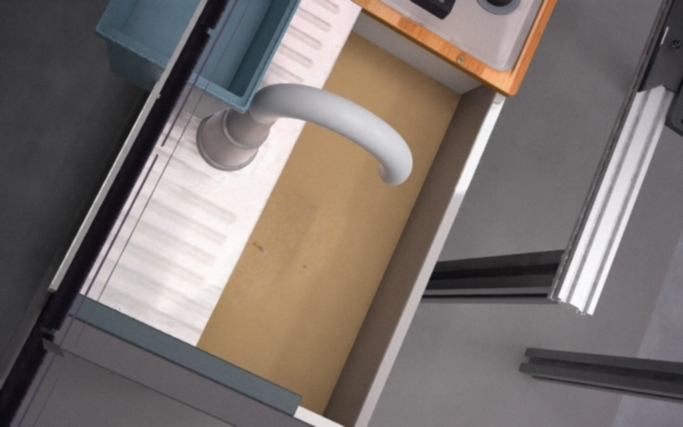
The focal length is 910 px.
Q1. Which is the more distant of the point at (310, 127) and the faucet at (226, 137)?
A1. the point at (310, 127)

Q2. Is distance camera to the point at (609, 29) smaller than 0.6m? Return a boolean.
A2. false

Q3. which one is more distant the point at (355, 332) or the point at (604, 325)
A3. the point at (604, 325)

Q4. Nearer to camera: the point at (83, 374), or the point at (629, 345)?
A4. the point at (83, 374)

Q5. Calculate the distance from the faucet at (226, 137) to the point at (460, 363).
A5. 0.80m

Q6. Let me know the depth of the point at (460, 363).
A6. 1.37m

